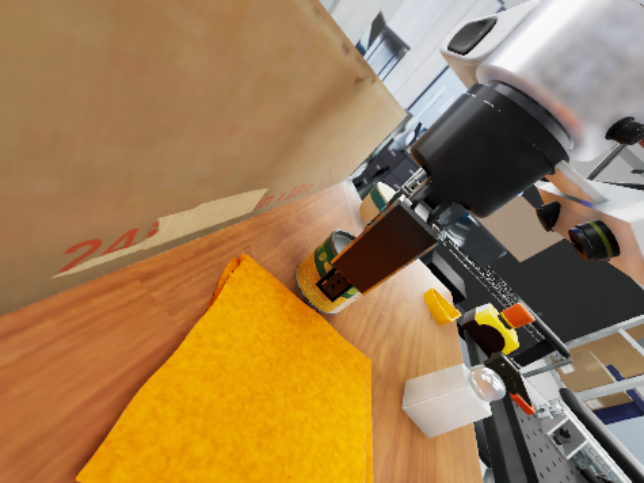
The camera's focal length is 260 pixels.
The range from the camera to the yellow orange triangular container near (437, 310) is 0.428 m.
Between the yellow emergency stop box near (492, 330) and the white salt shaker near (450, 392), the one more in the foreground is the white salt shaker.
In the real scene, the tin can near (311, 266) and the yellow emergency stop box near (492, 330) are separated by 0.458 m, point to point.
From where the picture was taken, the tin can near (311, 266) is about 0.240 m away.
